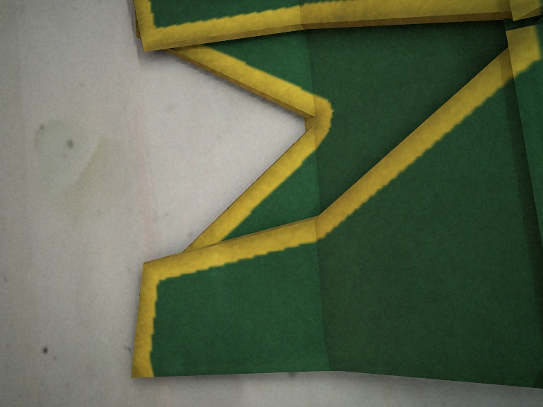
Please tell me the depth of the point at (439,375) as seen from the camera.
0.130 meters
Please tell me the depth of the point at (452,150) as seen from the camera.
0.130 meters
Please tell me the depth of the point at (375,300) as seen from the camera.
0.144 meters
